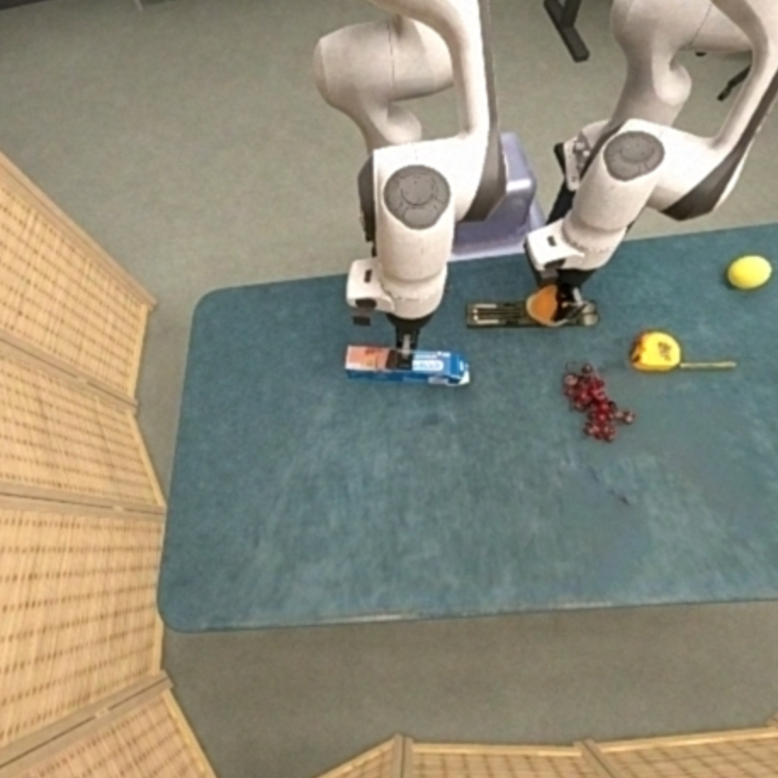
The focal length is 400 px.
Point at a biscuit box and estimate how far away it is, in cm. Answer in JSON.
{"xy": [444, 362], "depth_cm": 76.8}
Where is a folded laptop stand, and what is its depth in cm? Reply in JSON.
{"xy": [493, 318], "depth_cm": 83.0}
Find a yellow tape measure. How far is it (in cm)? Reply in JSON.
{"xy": [654, 347], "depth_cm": 76.1}
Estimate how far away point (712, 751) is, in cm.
100.8
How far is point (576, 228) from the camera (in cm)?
59.0
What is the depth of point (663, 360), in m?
0.75
